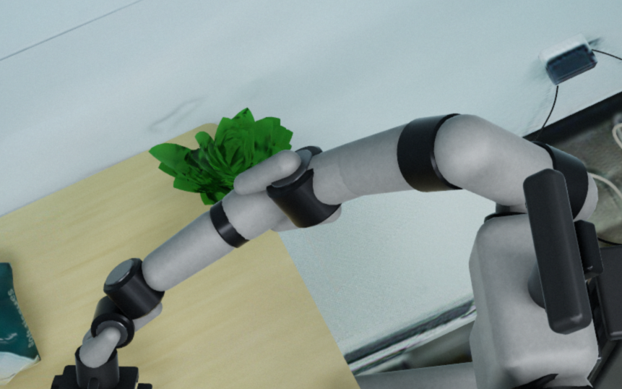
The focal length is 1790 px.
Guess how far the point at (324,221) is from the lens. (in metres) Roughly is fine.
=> Roughly 2.2 m from the viewpoint.
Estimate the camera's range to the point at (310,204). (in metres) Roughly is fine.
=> Looks like 2.2 m.
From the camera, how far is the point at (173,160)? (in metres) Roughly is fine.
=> I'd estimate 2.5 m.
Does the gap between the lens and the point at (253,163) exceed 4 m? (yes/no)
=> No.
